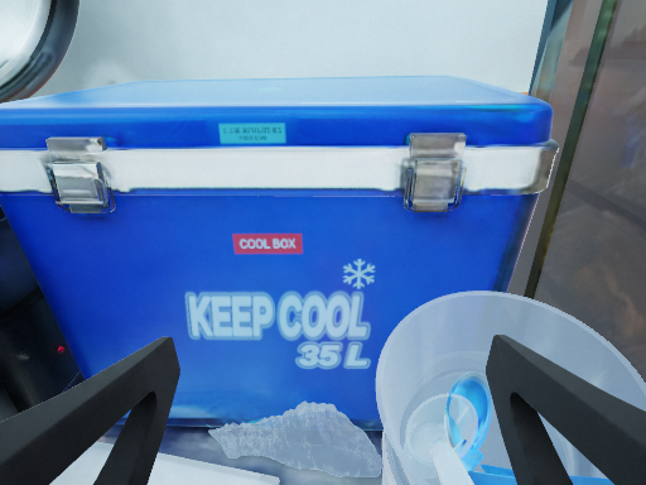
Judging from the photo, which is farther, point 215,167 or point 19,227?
point 19,227

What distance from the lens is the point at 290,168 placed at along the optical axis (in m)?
0.316

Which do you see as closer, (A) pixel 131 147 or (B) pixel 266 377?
(A) pixel 131 147

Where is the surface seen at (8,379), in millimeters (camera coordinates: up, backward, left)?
(-138, -386, 317)

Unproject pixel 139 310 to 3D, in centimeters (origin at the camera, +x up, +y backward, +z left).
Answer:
(-6.9, -39.0, 18.7)

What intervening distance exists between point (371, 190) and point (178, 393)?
12.93 inches

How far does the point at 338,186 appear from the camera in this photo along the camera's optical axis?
12.67 inches

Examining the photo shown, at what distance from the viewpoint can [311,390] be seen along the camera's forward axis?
43.5 cm

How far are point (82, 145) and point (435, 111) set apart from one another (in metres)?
0.287

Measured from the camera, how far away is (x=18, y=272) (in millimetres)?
400

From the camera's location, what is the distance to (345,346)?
1.325ft

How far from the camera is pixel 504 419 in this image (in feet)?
0.318

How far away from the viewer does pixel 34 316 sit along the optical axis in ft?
1.304

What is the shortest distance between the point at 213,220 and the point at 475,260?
24.3 centimetres

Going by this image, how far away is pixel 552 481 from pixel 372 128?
26.6 cm

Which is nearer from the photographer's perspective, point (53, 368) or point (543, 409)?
point (543, 409)

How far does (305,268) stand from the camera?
36.3 centimetres

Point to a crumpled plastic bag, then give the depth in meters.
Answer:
(333, 437), 0.416 meters
